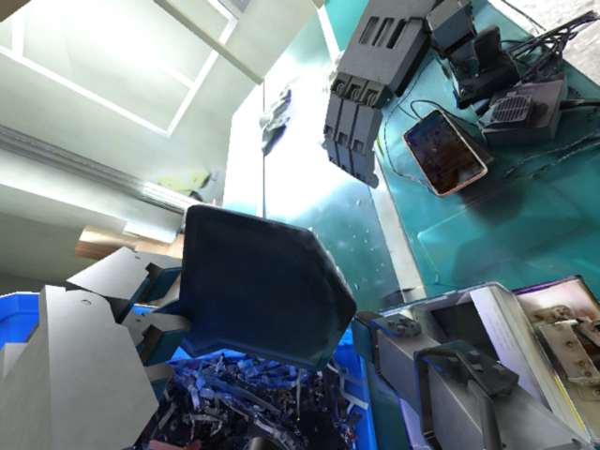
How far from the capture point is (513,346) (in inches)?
8.16

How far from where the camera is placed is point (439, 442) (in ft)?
0.336

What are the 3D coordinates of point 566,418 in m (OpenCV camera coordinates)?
(0.194, 0.141, 0.183)

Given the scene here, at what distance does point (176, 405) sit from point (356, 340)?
398 mm

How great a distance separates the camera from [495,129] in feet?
1.235

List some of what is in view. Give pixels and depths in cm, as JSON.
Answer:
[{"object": "phone", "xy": [429, 134], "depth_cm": 45.5}, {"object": "black power supply", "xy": [516, 121], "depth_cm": 34.6}, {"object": "black plate", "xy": [234, 262], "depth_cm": 15.6}]

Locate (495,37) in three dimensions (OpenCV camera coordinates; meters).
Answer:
(0.287, -0.276, 0.370)

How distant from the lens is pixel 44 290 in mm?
82

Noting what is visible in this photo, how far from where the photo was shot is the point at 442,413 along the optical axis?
0.096 metres

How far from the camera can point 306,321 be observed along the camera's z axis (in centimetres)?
17.1

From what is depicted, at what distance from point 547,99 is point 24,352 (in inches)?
21.00

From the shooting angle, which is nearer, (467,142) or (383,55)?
(383,55)

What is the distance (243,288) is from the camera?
165 mm

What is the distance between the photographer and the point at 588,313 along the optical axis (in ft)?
0.747

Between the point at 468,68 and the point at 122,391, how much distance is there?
422 millimetres

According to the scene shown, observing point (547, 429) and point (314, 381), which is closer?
point (547, 429)

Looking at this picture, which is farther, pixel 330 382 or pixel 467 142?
pixel 330 382

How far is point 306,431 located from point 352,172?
0.415 m
